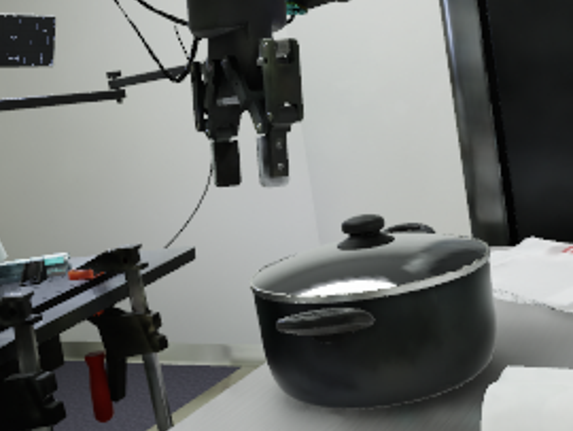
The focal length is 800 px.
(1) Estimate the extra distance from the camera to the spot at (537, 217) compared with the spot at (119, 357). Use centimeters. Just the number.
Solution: 33
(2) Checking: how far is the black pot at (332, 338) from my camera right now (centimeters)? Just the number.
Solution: 70
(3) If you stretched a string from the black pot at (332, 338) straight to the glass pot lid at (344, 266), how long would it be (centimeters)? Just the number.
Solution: 8
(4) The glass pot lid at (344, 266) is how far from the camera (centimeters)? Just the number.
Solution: 76
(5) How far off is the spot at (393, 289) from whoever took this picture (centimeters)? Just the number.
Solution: 71
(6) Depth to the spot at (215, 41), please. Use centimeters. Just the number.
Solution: 61
